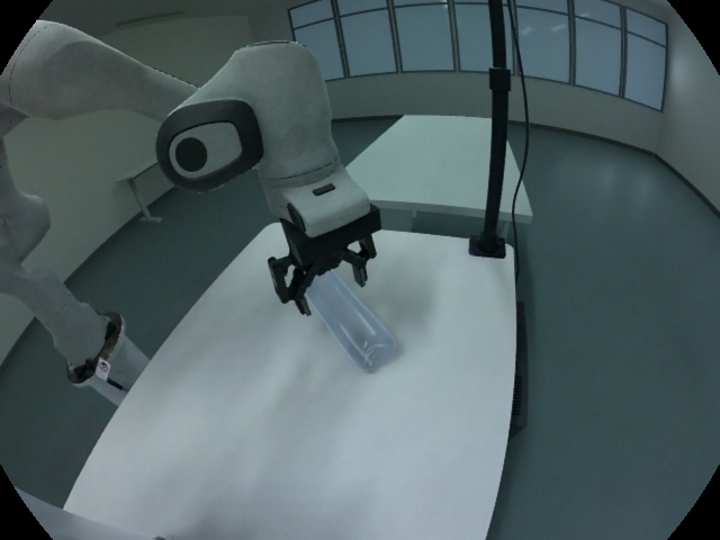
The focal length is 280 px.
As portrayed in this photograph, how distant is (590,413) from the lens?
78.9 centimetres

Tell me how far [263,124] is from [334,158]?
0.079 metres

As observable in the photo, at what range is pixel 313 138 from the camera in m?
0.236

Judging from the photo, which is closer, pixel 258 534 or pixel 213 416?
pixel 258 534

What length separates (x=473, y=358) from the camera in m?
0.358

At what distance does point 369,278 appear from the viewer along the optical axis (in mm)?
512

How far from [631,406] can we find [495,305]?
117.1 cm

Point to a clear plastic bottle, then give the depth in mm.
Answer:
[343,307], 384 mm

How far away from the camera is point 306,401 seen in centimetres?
34.7

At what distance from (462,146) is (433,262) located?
29.23 inches

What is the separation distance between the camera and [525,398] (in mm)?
575

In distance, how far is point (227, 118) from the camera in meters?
0.189

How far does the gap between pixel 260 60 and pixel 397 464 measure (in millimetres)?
425

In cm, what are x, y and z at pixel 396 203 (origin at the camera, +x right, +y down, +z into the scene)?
(9.6, -17.5, 71.9)

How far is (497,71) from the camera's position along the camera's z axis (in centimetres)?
30.1

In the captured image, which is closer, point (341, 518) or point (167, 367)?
point (341, 518)

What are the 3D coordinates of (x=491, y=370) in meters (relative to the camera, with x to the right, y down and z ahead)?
(0.178, 0.137, 0.338)
